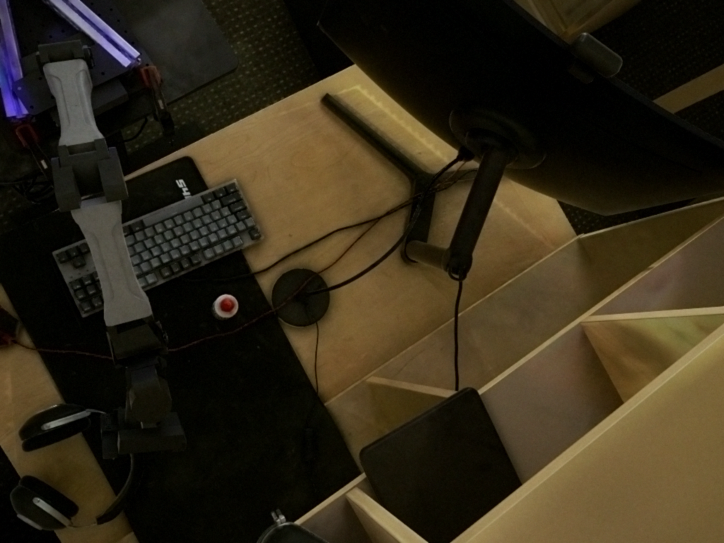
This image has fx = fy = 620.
Q1. What's the camera's distance to the headphones at 36,502?
A1. 99.3 centimeters

Q2. What's the camera's distance to the inline cord switch at 308,434?
A2. 119.3 centimeters

Q3. What's the camera's distance to the black computer monitor at 455,89?
A3. 99.5 centimeters

Q4. What's the camera's distance to the spot at 142,327?
A4. 93.6 centimeters

Q5. What's the camera's distance to the spot at 165,429?
A5. 94.9 centimeters

